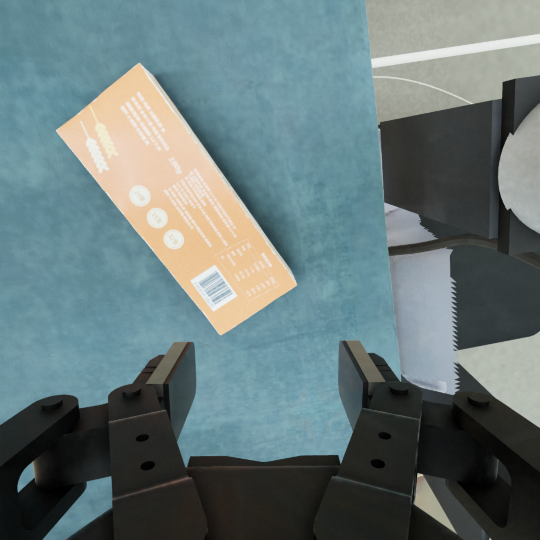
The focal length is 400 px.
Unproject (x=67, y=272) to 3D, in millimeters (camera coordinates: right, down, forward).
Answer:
(-204, 2, 406)

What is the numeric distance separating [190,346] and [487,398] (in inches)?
3.70

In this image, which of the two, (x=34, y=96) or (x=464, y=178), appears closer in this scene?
(x=34, y=96)

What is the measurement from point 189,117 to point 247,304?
0.18 m

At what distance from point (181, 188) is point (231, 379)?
0.23m

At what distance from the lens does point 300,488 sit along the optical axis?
0.242 ft

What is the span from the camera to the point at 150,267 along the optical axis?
411mm

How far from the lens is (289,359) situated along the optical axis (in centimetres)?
45.4

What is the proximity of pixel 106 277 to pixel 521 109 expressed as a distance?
435 millimetres

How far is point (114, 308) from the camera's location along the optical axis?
0.42 m

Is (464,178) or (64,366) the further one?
(464,178)

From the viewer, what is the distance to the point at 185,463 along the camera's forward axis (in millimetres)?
482

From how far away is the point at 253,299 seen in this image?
37.5 cm

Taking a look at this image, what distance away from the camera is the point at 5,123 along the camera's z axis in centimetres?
36.3

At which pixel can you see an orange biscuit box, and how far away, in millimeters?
(145, 171), 335 millimeters

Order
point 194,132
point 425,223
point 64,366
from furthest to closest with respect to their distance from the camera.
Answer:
point 425,223 > point 64,366 > point 194,132

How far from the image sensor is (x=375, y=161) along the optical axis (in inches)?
15.73

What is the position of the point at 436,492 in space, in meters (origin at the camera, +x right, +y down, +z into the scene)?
(0.291, 0.389, 0.704)
